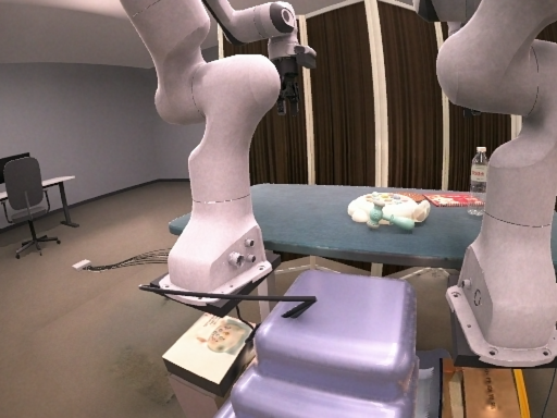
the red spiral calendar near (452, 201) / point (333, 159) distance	852 millimetres
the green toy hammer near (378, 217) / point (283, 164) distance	1083 millimetres
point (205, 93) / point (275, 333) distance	368 millimetres
